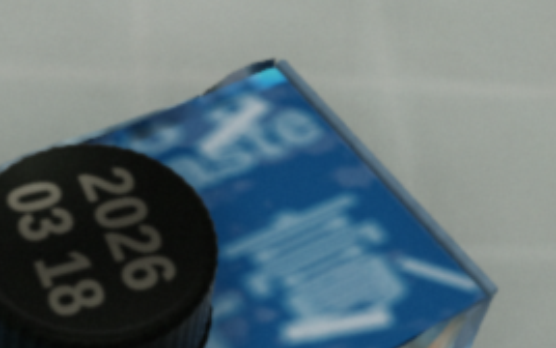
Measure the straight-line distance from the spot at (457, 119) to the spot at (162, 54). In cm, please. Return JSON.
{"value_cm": 5.7}

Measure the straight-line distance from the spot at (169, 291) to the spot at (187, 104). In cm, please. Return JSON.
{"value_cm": 4.5}

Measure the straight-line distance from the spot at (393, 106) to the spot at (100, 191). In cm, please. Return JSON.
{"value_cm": 11.4}

